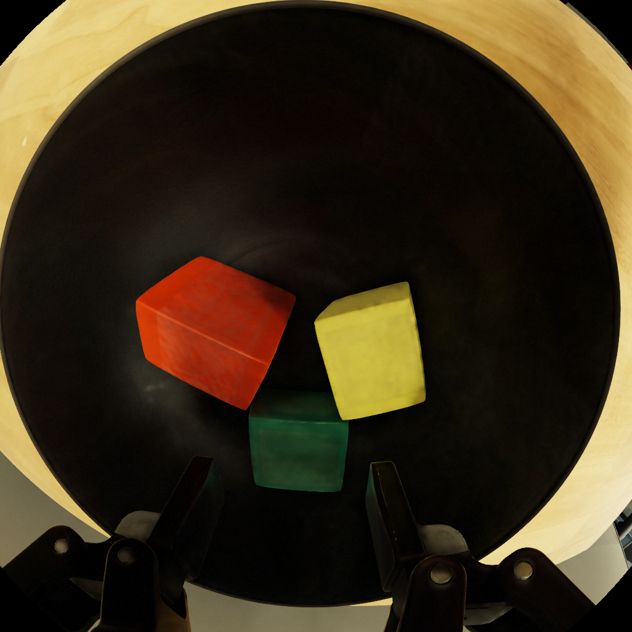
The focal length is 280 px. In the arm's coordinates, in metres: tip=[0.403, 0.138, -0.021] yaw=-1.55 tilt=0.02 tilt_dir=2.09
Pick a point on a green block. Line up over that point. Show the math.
Green block: at (287, 421)
Going straight down, the gripper lands at: (294, 464)
Error right in the picture ≈ -0.002 m
Error up in the picture ≈ 0.018 m
Picture right, in the arm's axes = (cos(yaw), sin(yaw)) = (cos(-1.55), sin(-1.55)) = (0.021, -1.000)
Picture up, in the arm's axes = (-sin(yaw), cos(yaw)) = (1.000, 0.021)
Move = error right × picture right + error up × picture up = -0.002 × (0.021, -1.000) + 0.018 × (1.000, 0.021) = (0.018, 0.002) m
Goal = tip + move = (0.403, 0.138) + (0.018, 0.002) = (0.421, 0.140) m
Distance to move = √(0.018² + 0.002²) = 0.018 m
Already lined up (within 0.02 m)? 0.018 < 0.02, so yes
